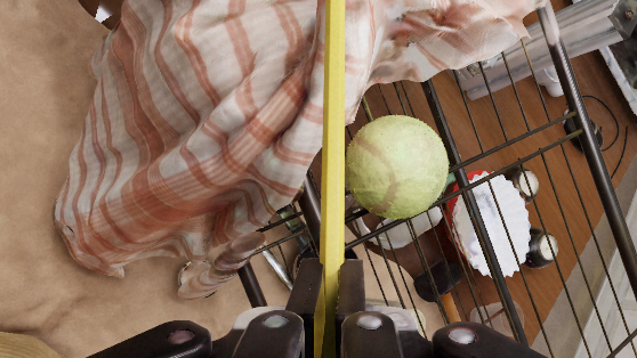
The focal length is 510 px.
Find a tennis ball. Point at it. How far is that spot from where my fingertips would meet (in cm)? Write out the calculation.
Where the fingertips would meet: at (332, 291), depth ≈ 15.3 cm
Tennis ball: at (408, 156), depth ≈ 28.7 cm
Forward = object depth − fingertip depth = 28.7 − 15.3 = 13.4 cm
Right of the fingertips ≈ 3.6 cm
Down from the fingertips ≈ -5.1 cm
Straight-line distance = √(forward² + right² + down²) = √(13.4² + 3.6² + (-5.1)²) = 14.8 cm
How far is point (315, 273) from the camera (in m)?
0.14
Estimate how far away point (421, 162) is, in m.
0.29
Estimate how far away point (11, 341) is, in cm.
45.8
